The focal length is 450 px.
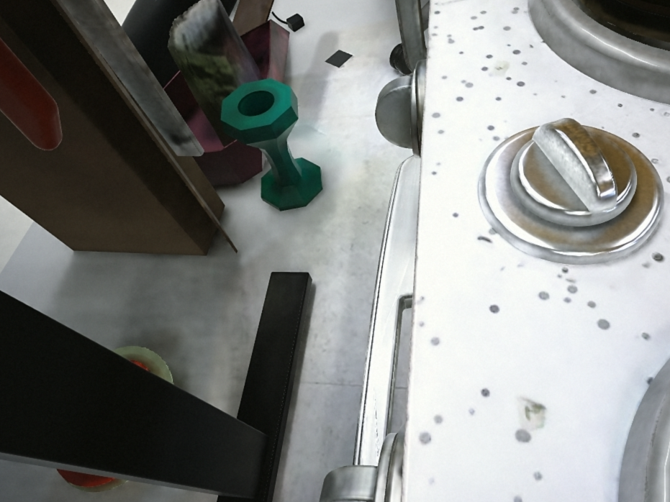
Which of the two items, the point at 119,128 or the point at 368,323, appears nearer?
the point at 119,128

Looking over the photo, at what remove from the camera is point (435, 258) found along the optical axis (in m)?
0.133

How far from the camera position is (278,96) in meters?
0.767

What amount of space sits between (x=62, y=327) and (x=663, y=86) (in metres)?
0.347

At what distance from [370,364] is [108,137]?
0.553 meters

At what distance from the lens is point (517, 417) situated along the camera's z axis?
0.105m

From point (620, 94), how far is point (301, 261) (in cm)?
70.7

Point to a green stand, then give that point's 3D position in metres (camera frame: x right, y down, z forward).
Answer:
(266, 100), at (-0.118, -0.266, 0.801)

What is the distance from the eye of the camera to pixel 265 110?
0.821m

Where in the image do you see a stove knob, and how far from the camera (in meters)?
(571,188), 0.123 meters

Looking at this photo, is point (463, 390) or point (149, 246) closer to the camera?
point (463, 390)

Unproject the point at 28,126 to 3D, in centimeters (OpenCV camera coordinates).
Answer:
(-17.9, -7.3, 27.9)

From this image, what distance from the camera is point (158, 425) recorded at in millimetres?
401

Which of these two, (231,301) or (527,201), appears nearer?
(527,201)

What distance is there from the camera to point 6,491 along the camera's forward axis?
0.724m

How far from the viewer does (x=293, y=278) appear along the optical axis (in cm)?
77.5

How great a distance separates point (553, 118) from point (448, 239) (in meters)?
0.064

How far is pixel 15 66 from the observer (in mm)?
250

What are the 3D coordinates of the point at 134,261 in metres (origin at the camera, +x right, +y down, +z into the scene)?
(-0.391, 0.021, 0.920)
